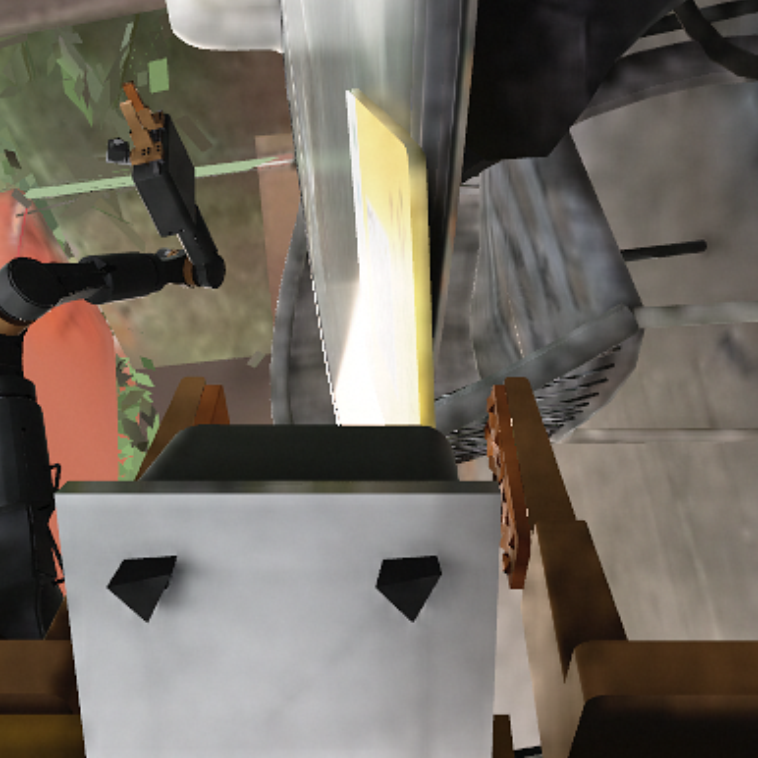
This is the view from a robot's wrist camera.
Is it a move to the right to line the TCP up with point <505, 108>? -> Yes.
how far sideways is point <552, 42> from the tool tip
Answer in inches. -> 1.4in to the right.
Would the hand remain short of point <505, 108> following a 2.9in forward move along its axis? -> No.
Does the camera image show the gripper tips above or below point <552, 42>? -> The gripper tips appear below point <552, 42> in the camera image.
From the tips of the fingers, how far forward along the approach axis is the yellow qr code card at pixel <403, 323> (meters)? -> 0.012m ahead.
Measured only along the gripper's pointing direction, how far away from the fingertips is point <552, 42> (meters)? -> 0.037m.
